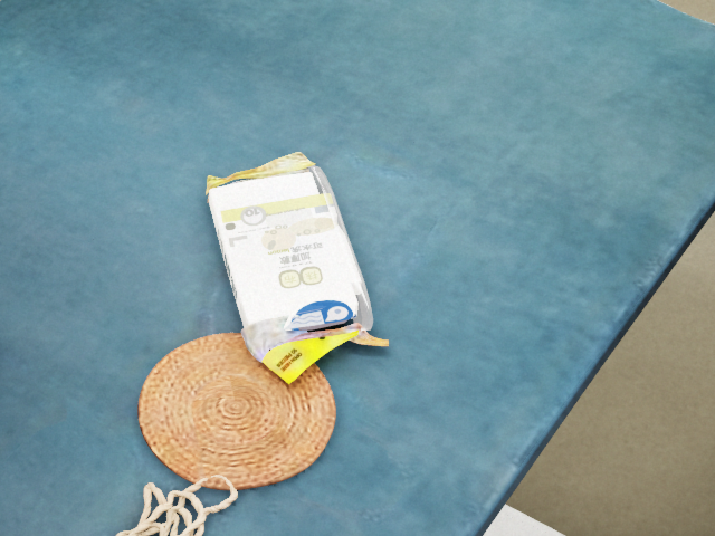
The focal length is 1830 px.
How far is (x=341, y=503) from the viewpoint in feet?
4.662

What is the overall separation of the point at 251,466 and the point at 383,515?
111mm

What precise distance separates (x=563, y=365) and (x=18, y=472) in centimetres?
45.6

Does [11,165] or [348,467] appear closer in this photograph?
[348,467]

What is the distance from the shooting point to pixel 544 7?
1.847m

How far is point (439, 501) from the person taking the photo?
142.7cm

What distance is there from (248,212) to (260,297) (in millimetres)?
100

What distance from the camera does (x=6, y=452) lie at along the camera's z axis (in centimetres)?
143.7

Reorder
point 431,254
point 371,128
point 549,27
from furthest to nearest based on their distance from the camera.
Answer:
1. point 549,27
2. point 371,128
3. point 431,254

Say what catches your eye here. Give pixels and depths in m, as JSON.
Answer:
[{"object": "beige twisted rope", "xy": [161, 507], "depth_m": 1.396}, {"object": "orange brown woven round coaster", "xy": [211, 396], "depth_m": 1.480}]

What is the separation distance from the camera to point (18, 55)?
1758 mm

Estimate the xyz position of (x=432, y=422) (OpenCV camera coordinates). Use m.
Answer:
(0.061, 0.125, 1.479)

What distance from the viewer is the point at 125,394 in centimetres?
148.3

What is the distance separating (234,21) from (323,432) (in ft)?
1.706

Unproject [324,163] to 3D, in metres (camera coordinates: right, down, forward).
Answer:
(-0.030, -0.096, 1.677)

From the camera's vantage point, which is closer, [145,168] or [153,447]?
[153,447]

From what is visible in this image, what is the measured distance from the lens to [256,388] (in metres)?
1.488

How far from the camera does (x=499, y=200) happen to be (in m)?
1.656
